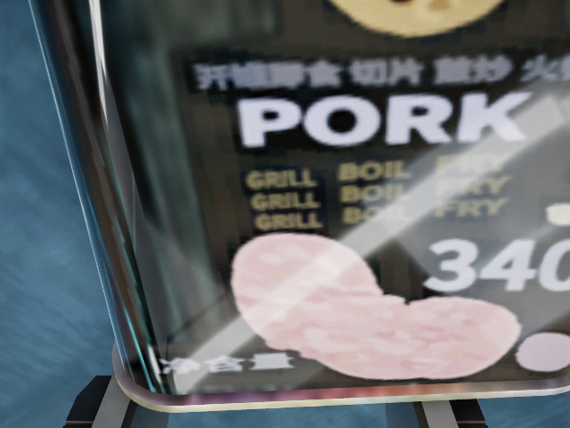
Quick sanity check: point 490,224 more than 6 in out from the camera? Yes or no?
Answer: No
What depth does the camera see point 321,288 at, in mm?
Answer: 72 mm
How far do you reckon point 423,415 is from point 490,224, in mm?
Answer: 39 mm
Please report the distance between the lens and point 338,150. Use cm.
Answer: 5.9 cm
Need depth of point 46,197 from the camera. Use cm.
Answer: 11.8 cm
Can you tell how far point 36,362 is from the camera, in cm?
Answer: 14.9 cm
